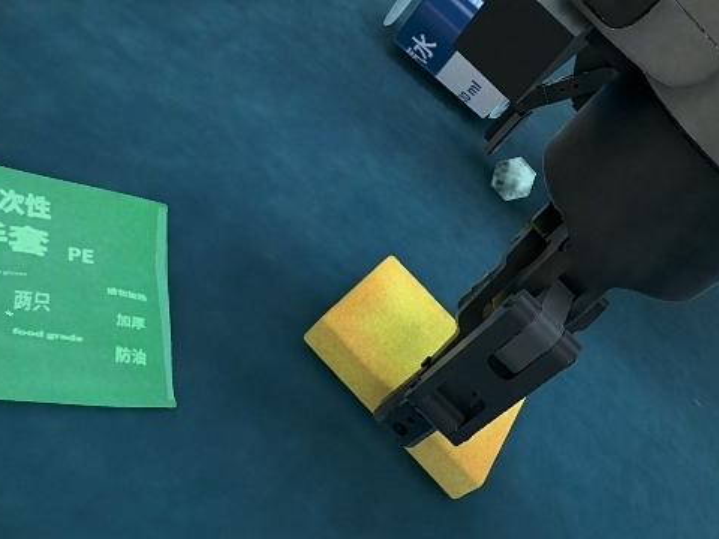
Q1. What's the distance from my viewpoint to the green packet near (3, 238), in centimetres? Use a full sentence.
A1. The photo places the green packet near (3, 238) at a depth of 24.5 centimeters.

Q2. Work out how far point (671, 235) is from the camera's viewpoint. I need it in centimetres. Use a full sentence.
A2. From the viewpoint of this photo, point (671, 235) is 19.0 centimeters away.

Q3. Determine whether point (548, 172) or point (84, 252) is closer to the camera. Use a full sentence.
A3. Checking point (548, 172) against point (84, 252), the one with less depth is point (548, 172).

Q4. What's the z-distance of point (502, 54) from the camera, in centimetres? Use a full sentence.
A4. The camera is separated from point (502, 54) by 18.2 centimeters.

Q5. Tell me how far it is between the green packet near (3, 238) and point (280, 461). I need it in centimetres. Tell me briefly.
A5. Straight-line distance, the green packet near (3, 238) to point (280, 461): 13.2 centimeters.

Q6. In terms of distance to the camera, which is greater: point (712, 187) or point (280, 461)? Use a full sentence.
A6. Of point (712, 187) and point (280, 461), the one sitting further away is point (280, 461).

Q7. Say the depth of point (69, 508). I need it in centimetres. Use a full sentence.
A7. In camera coordinates, point (69, 508) has a depth of 21.1 centimeters.

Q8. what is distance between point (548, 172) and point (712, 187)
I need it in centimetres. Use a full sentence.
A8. Point (548, 172) and point (712, 187) sit about 5.2 centimeters from each other.

